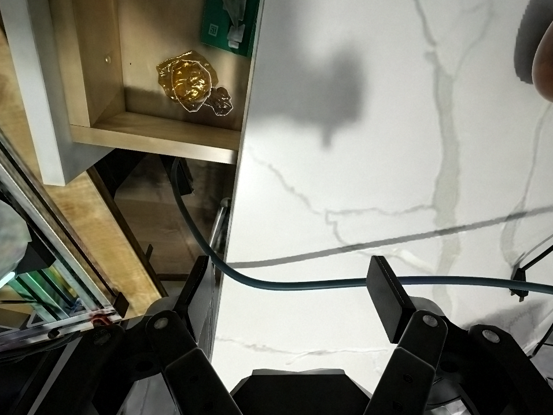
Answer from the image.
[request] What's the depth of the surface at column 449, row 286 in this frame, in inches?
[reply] 13.9 inches
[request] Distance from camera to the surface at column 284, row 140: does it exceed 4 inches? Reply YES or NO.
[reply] YES
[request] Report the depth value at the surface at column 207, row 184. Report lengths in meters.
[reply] 1.186 meters
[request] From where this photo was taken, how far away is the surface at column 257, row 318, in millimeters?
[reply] 318 millimeters
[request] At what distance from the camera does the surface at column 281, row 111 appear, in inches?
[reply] 7.9 inches
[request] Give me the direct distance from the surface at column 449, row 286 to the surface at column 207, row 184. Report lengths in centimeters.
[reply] 103.0 centimeters
